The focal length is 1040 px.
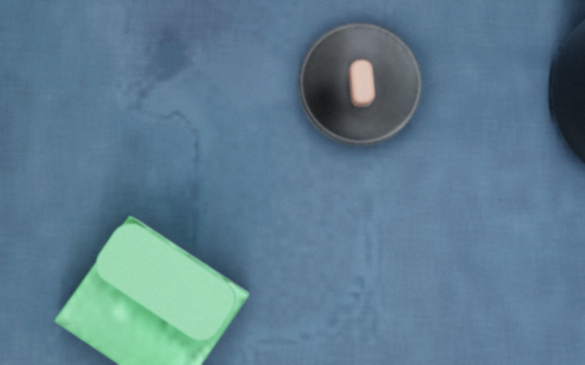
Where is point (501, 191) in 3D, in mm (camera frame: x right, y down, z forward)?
(98, 4, 489)

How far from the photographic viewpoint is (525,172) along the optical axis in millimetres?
491

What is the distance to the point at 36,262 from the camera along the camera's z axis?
0.480 m

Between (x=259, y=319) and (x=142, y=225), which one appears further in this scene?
(x=259, y=319)

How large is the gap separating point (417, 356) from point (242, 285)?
0.286 feet

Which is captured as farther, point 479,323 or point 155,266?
point 479,323

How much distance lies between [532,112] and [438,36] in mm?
57

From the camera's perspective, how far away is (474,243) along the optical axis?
48.7cm

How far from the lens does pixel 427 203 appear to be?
488 millimetres

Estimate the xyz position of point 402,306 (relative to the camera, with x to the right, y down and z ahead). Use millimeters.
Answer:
(51, 58, 483)

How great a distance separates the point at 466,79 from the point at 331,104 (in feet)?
0.217

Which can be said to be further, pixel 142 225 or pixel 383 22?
pixel 383 22

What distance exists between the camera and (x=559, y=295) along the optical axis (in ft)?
1.593

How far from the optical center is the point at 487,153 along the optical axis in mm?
491

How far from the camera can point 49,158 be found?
1.589 feet

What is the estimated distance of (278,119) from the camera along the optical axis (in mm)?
489

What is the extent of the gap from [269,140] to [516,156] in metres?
0.117

